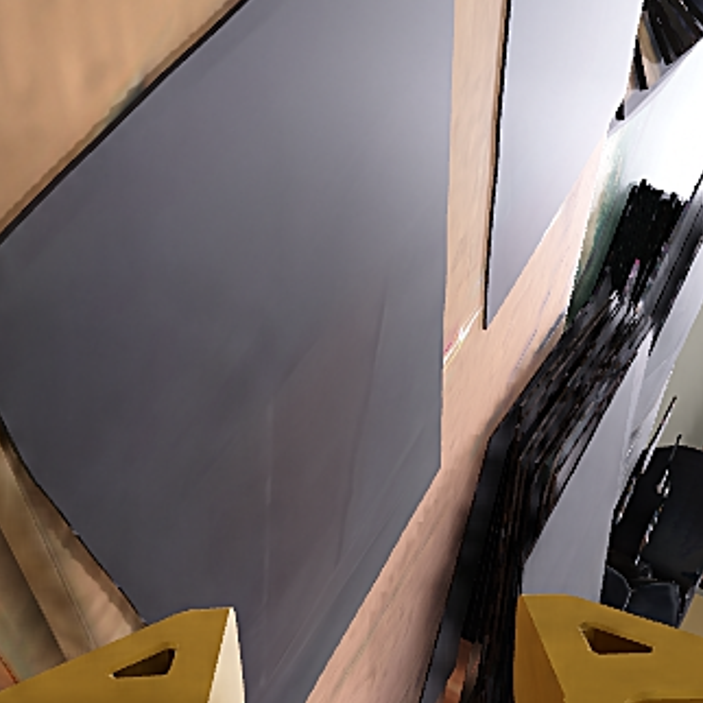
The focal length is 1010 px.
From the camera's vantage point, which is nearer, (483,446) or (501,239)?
(501,239)

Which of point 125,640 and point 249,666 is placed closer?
point 125,640

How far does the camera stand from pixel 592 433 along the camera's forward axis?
44.4 cm

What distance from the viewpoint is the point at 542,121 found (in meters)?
0.311

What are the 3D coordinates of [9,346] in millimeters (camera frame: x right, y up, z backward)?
(-42, 1, -124)

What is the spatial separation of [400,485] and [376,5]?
0.603ft

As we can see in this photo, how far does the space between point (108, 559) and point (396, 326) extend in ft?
0.368

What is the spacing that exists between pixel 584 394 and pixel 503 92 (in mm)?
228

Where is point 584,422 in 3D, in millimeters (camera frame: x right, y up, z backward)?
(101, -31, -444)

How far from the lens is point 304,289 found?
0.198 m

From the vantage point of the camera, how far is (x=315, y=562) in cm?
27.7

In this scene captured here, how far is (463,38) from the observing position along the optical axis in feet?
0.748

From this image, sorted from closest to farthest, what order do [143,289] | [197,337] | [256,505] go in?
1. [143,289]
2. [197,337]
3. [256,505]

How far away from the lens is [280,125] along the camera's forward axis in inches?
6.45

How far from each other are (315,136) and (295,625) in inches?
6.14

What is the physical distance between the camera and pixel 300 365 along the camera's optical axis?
0.695 feet

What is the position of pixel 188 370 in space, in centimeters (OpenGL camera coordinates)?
(-2.7, -0.3, -16.9)

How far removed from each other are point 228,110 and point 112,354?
40 mm

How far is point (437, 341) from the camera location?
0.989 feet

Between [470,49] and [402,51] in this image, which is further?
[470,49]

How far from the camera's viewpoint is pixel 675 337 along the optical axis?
67.7cm

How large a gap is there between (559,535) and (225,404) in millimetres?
296

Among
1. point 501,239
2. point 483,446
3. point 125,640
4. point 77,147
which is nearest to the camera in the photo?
point 125,640
